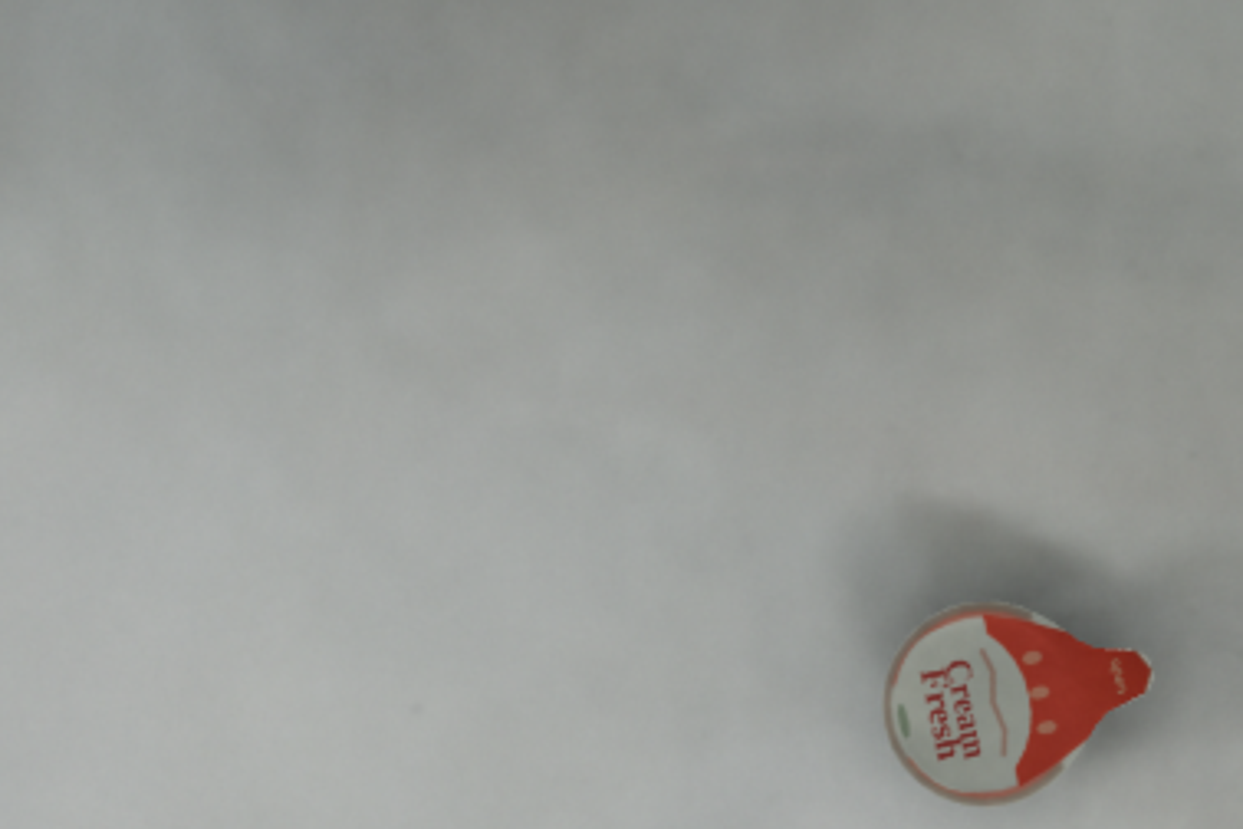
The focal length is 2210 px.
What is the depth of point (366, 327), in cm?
43.7
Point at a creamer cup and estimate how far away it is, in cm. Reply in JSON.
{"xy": [955, 731], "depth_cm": 37.6}
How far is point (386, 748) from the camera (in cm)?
43.7
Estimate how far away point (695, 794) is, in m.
0.419
